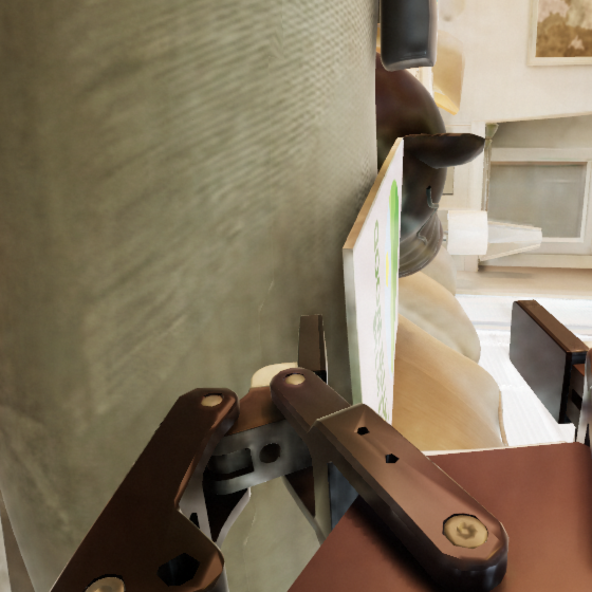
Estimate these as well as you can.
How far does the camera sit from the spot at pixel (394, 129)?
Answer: I'd say 415 mm.
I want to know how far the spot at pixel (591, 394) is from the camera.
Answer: Approximately 99 mm.
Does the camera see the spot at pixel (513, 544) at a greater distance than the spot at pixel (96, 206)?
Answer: No
